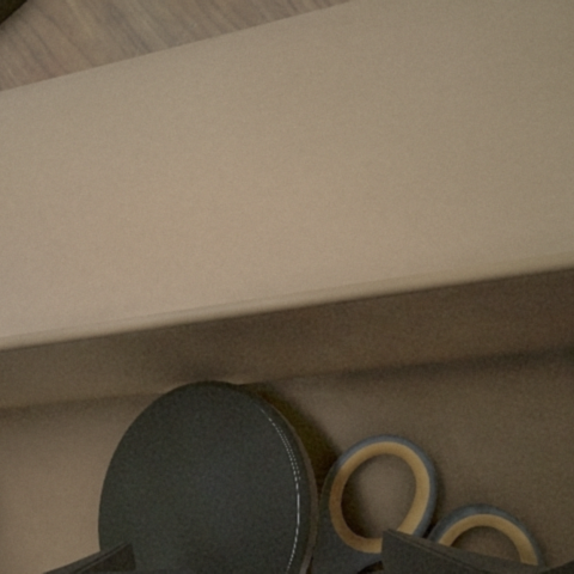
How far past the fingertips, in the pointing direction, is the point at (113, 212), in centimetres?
Roughly 2.5 cm

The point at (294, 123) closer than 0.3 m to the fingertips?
Yes

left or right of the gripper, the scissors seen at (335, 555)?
Right

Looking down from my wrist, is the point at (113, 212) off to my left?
Yes

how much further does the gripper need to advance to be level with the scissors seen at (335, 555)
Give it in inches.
Roughly 1.2 in

